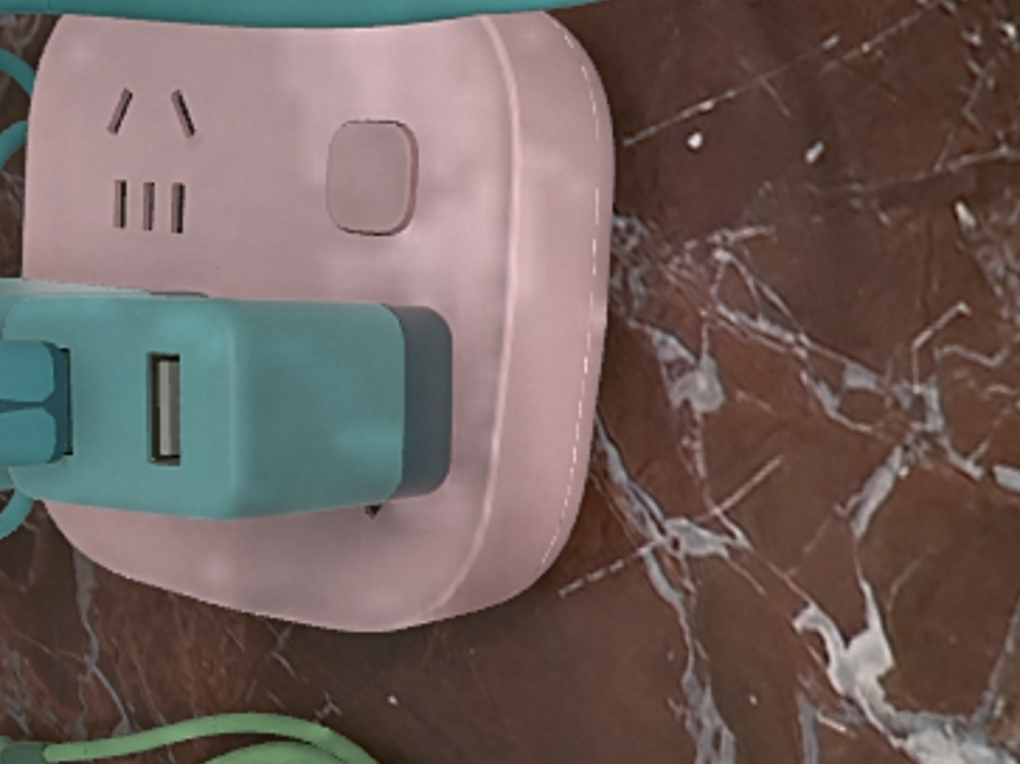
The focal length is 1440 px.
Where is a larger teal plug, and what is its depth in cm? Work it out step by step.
Position in the image: (88, 428)
Opposite edges: (84, 505), (88, 295)
Size in the image = sqrt((88 - 84)^2 + (505 - 295)^2) = 210 px
True size ≈ 2.6 cm
Depth = focal length * true size / size in the image = 1440 * 2.6 / 210 = 17.8 cm
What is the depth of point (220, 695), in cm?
27.6
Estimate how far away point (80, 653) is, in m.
0.29
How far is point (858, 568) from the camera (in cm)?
20.8
